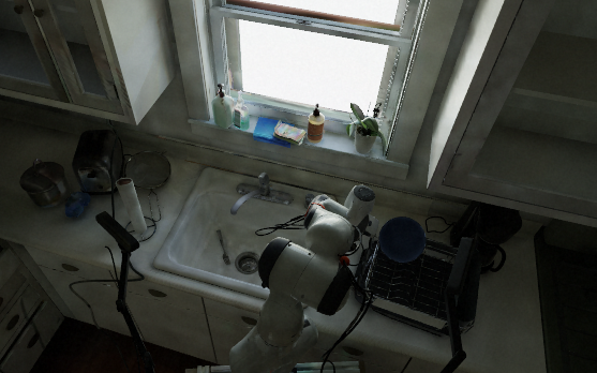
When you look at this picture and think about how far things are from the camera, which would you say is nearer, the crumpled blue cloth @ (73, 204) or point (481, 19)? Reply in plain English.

Pretty sure it's point (481, 19).

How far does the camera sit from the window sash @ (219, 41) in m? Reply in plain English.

Roughly 1.71 m.

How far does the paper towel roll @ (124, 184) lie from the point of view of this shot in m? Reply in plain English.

Estimated at 1.62 m.

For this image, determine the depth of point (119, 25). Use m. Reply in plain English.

Roughly 1.33 m.

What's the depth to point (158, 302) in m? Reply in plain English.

The depth is 1.90 m.

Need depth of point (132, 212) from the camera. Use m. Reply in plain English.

Around 1.73 m.

